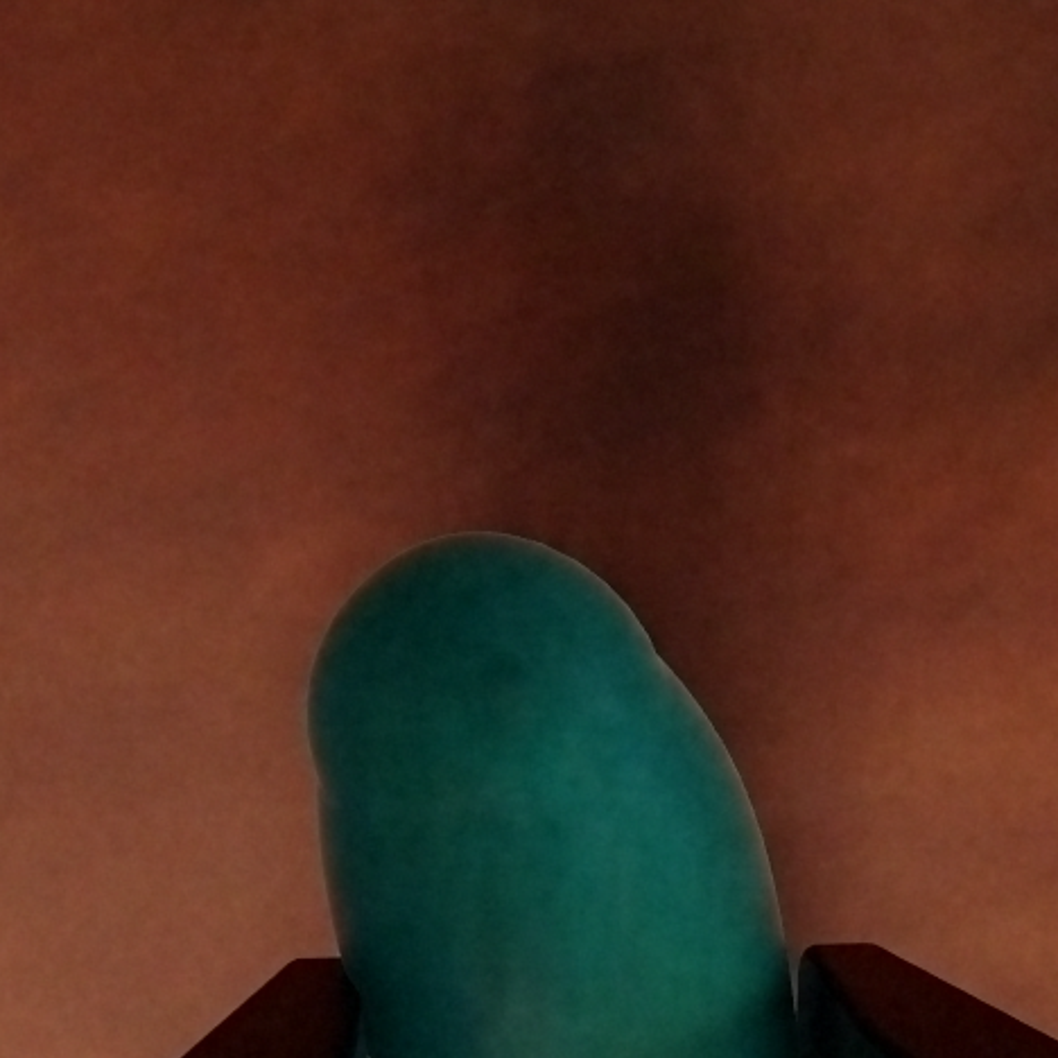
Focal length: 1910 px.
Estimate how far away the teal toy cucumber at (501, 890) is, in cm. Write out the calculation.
True size ≈ 2.3 cm
Edge pixels: (330, 915), (766, 853)
Size in the image = √((766 − 330)² + (915 − 853)²) = 440 px
Depth = focal length × true size ÷ size in the image = 1910 × 2.3 ÷ 440 = 10.0 cm
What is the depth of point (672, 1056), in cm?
9.6
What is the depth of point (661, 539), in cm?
12.5
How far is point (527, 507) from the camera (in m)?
0.125
